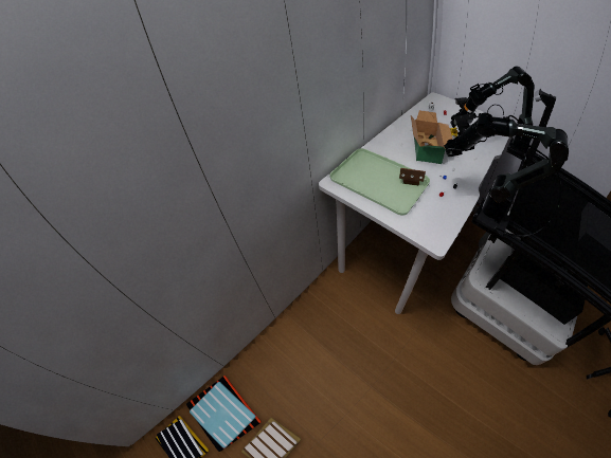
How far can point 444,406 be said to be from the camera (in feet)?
3.956

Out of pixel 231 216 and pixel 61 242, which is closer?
pixel 61 242

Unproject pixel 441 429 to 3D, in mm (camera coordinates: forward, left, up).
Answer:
(1130, -708, -1029)

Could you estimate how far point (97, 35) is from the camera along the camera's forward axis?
377 millimetres

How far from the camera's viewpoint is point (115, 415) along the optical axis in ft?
3.059

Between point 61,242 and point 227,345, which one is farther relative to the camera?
point 227,345

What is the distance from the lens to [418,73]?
4.799 ft

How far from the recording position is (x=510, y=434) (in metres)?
1.012

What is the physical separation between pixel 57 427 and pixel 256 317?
114.1 centimetres

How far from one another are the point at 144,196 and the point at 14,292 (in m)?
0.449

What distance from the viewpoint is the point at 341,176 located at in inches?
48.74

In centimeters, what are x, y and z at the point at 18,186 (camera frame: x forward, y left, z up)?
(38.8, 59.6, 8.9)

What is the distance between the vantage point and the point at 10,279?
43.0 centimetres

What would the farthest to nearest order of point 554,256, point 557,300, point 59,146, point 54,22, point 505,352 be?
point 505,352, point 557,300, point 554,256, point 59,146, point 54,22

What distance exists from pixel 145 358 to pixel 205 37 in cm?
110.8

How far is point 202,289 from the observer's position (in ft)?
3.331

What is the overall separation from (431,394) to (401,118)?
1.508m
